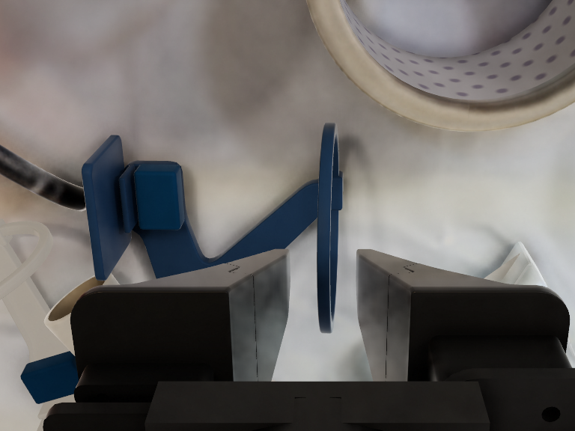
1. Which way to the blue ring holder seen at (135, 197) from the tool tip, left or right? Tell me briefly.
Going by the photo, left.
2. How far above or below the gripper's pointing line is the beige tape roll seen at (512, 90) in the wrist camera image? Tell me briefly.
That's 4.3 cm up, gripper frame.
3. What is the depth gap between the gripper fingertips and the beige tape roll, along the approach direction only? Tell me briefly.
1.6 cm along the approach axis.
4. What's the along-axis gap between the gripper tips and the blue ring holder seen at (135, 197)? Tell me briefly.
5.1 cm ahead.
5. Is 10 cm more than the distance from the fingertips to the point at (247, 255)?
yes
6. How far away is the point at (92, 208) from the hand's fingertips? Tell me briefly.
Something like 7.3 cm.
7. how far in front of the tool tip is the point at (368, 46), along the approach
Tell me briefly.
2.3 cm or so.
